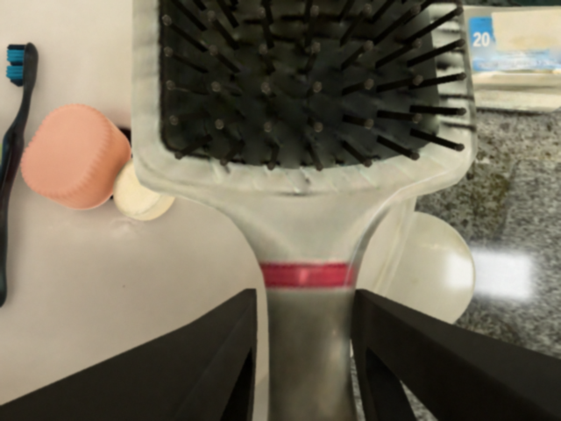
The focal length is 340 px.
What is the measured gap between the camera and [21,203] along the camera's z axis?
0.243 m

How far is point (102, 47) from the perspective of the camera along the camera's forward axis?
0.815 ft

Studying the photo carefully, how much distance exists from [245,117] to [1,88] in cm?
26.5

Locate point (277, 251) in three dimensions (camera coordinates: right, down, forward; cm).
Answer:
(-0.1, 0.9, 7.8)

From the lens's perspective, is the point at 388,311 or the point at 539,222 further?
the point at 539,222

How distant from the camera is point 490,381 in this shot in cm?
3.3

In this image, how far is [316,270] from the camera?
78 millimetres

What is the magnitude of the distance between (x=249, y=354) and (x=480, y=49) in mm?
252

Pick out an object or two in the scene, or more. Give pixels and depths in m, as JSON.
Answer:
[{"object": "pink holder lid", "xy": [87, 146], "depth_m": 0.214}, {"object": "white soap dish", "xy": [521, 99], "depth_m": 0.246}]

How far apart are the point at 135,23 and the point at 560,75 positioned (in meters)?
0.263

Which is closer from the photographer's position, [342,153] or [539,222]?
[342,153]

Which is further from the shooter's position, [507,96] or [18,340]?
[507,96]

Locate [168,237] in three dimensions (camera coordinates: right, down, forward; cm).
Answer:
(-7.4, 1.8, 22.9)

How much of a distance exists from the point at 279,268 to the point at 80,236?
21.2 cm

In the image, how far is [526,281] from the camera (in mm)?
246

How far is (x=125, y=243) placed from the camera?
23.4 cm

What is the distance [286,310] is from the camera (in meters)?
0.077

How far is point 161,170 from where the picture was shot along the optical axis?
0.080 metres
